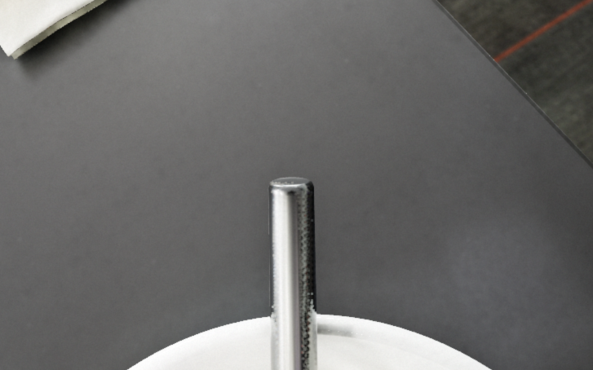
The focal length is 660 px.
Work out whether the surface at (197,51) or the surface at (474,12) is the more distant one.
Probably the surface at (474,12).
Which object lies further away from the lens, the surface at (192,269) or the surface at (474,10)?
The surface at (474,10), by depth.
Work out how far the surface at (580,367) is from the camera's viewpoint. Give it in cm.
The camera is 19.2 centimeters from the surface at (580,367).
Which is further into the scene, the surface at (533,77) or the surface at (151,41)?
The more distant is the surface at (533,77).
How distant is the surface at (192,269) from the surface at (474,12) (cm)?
Estimated: 94.3 centimeters.
